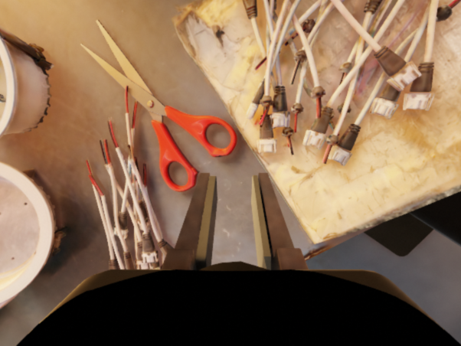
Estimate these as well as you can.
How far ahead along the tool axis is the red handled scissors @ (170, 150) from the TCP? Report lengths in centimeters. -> 10.7
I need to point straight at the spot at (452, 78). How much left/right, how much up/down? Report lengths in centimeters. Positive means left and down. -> -16.3, -3.2
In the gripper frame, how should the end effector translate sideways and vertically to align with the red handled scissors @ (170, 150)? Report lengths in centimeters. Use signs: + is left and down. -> +6.2, +3.7
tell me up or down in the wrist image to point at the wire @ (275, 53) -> up
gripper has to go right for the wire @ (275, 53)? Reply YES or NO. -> YES
